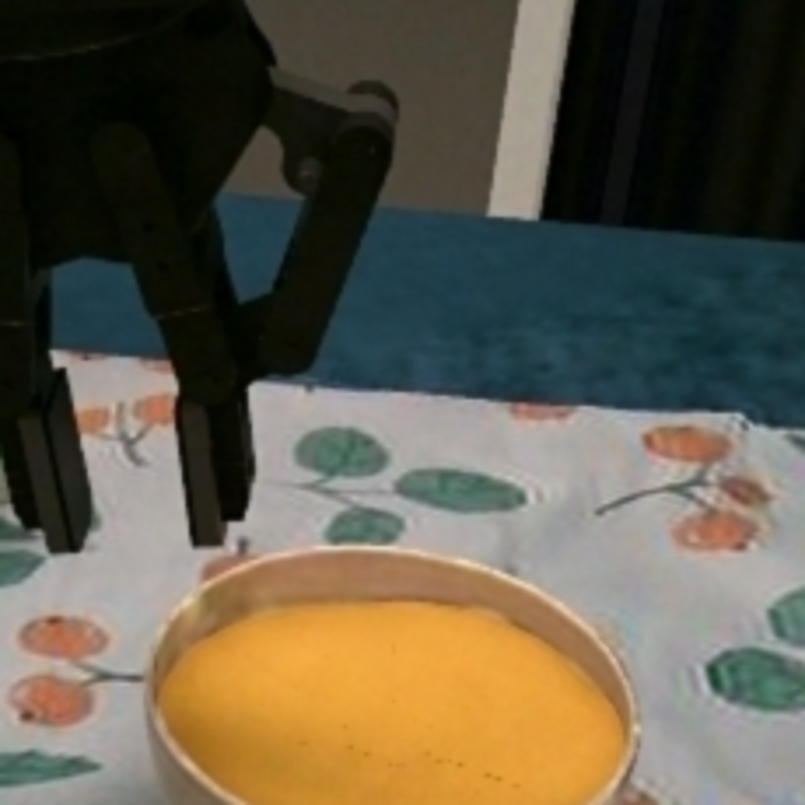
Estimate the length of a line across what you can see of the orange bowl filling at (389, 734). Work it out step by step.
Physical span ≈ 2.3 cm
Edges: (346, 716), (429, 751)
Apparent span = √((429 - 346)² + (751 - 716)²) = 90 px
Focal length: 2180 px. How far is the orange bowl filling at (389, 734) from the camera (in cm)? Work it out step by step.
Distance = focal length · physical span / apparent span = 2180 · 2.3 / 90 = 55.7 cm
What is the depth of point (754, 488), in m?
0.721
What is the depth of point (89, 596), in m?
0.636
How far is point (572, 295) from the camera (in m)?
0.832
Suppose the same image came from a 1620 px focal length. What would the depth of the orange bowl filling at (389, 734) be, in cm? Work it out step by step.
Distance = focal length · physical span / apparent span = 1620 · 2.3 / 90 = 41.4 cm
